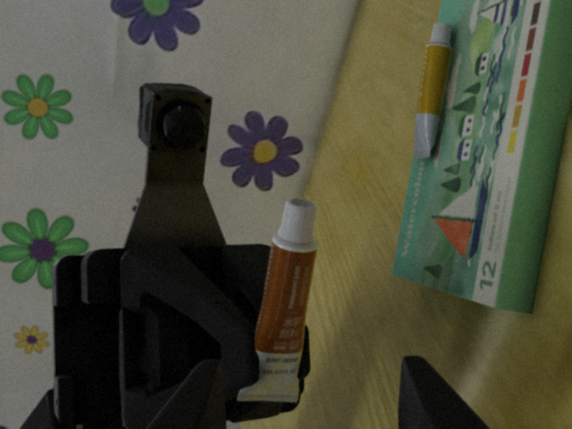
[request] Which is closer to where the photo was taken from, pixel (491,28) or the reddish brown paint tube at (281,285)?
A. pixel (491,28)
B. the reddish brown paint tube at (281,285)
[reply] B. the reddish brown paint tube at (281,285)
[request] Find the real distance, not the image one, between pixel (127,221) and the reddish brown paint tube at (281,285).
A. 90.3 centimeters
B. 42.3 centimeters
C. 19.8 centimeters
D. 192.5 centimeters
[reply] B. 42.3 centimeters
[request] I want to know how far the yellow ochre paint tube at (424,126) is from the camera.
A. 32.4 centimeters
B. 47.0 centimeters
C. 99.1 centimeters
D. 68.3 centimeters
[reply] A. 32.4 centimeters
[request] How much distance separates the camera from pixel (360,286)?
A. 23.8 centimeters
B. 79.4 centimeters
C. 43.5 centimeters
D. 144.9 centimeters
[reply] C. 43.5 centimeters
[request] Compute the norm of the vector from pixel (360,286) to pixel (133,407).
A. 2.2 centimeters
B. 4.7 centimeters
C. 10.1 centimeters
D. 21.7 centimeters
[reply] D. 21.7 centimeters
